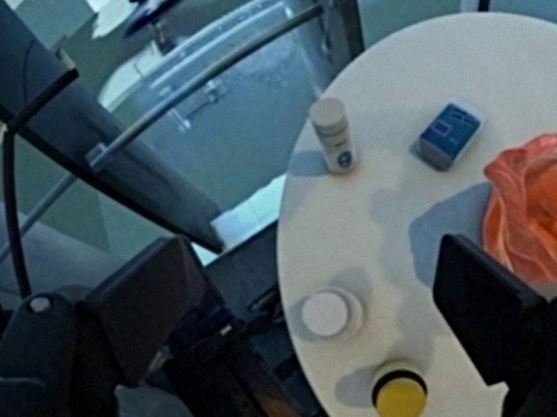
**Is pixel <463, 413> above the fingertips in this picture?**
no

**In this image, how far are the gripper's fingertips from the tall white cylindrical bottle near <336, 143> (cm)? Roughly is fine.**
27

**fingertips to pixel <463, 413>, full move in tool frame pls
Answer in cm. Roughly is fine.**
17 right; 27 down; 10 forward

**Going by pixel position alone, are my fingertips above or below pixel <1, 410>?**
above

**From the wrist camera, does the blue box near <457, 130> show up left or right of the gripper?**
right

